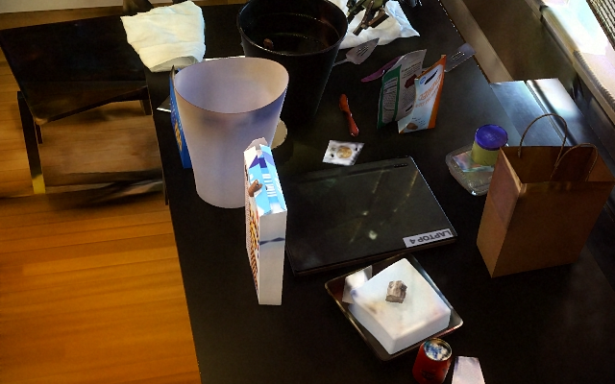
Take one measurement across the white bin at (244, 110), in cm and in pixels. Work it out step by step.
Physical span ≈ 20.8 cm
Edge pixels: (185, 140), (277, 124)
Span in pixels = sqrt((277 - 185)^2 + (140 - 124)^2) = 93 px
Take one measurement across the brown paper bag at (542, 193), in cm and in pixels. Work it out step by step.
Physical span ≈ 32.4 cm
Edge pixels: (502, 275), (567, 145)
Span in pixels = sqrt((567 - 502)^2 + (275 - 145)^2) = 145 px
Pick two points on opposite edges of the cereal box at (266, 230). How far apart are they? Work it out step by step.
Physical span ≈ 35.8 cm
Edge pixels: (264, 138), (268, 304)
Span in pixels = sqrt((268 - 264)^2 + (304 - 138)^2) = 166 px
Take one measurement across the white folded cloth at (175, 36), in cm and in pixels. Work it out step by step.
Physical span ≈ 21.4 cm
Edge pixels: (132, 46), (203, 30)
Span in pixels = sqrt((203 - 132)^2 + (46 - 30)^2) = 73 px
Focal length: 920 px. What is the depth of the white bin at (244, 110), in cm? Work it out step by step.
Distance from the camera = focal length * physical span / span in pixels = 920 * 20.8 / 93 = 205.8 cm
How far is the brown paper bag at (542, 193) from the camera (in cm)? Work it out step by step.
Distance from the camera = focal length * physical span / span in pixels = 920 * 32.4 / 145 = 205.6 cm
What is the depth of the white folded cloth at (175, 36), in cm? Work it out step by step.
Distance from the camera = focal length * physical span / span in pixels = 920 * 21.4 / 73 = 269.7 cm
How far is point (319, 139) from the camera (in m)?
2.385
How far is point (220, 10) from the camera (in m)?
2.780
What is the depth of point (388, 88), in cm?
236.6
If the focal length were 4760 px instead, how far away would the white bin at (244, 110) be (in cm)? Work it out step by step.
Distance from the camera = focal length * physical span / span in pixels = 4760 * 20.8 / 93 = 1064.6 cm
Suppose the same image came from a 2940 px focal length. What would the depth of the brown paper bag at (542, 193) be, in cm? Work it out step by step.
Distance from the camera = focal length * physical span / span in pixels = 2940 * 32.4 / 145 = 656.9 cm
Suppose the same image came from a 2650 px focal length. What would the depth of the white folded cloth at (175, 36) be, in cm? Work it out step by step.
Distance from the camera = focal length * physical span / span in pixels = 2650 * 21.4 / 73 = 776.8 cm
